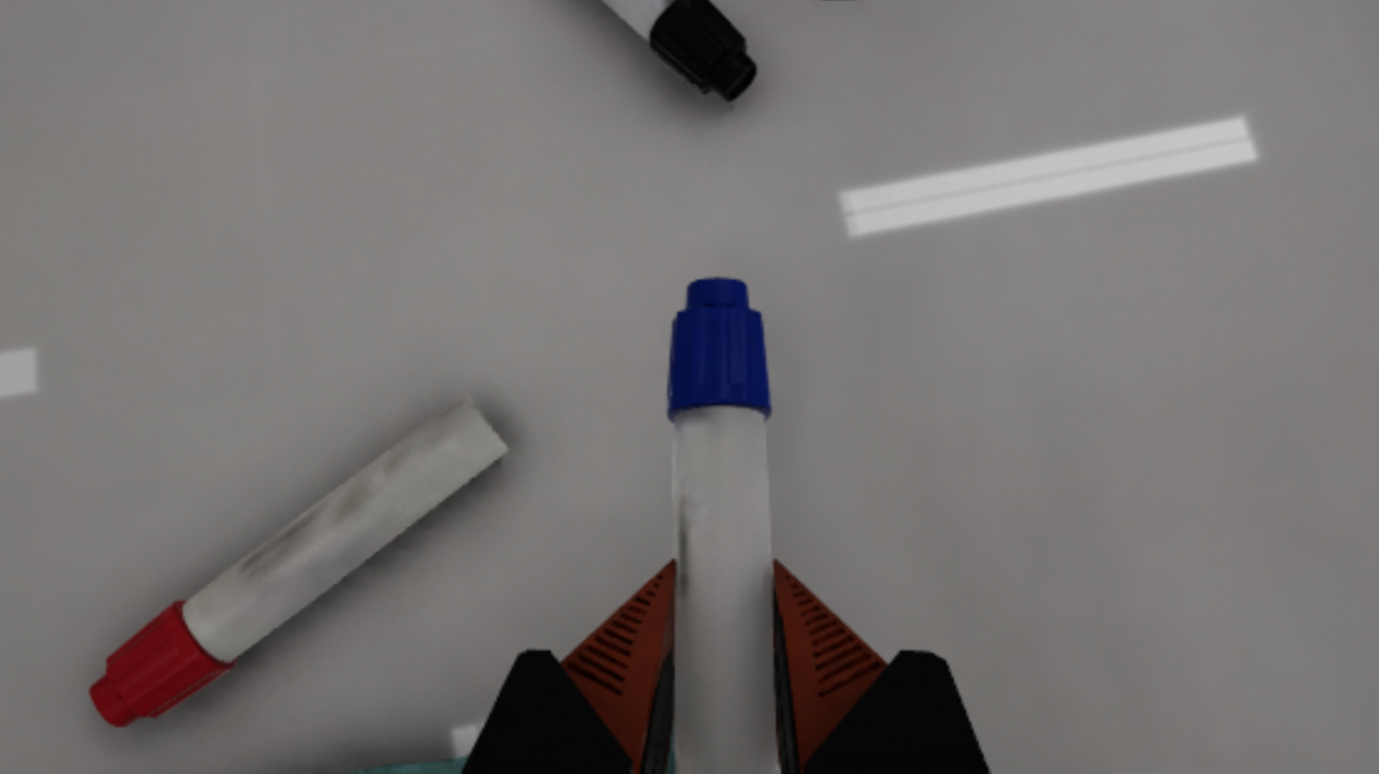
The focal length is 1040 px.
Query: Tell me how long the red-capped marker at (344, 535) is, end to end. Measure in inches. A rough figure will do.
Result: 4
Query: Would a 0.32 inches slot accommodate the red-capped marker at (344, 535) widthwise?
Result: No.
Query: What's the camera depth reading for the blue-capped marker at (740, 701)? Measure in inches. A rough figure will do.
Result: 7
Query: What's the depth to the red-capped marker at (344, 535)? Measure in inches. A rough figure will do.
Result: 10
